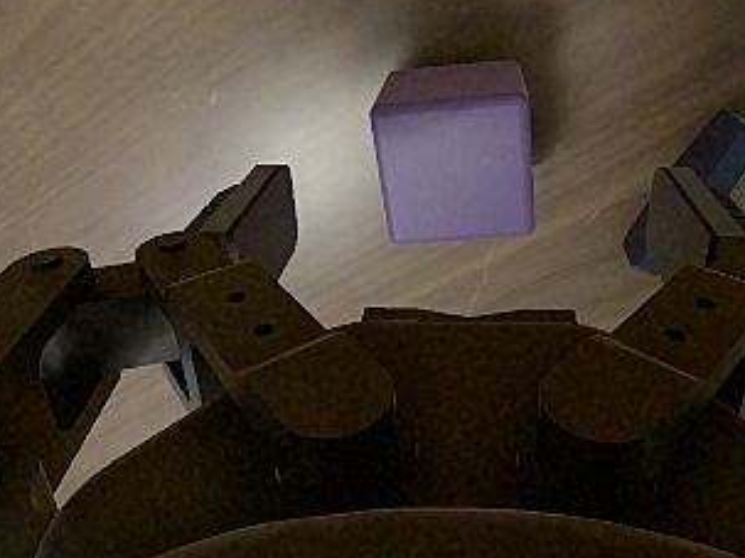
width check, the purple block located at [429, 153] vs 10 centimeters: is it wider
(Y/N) N
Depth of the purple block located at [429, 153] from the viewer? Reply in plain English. It's 16.5 centimeters away.
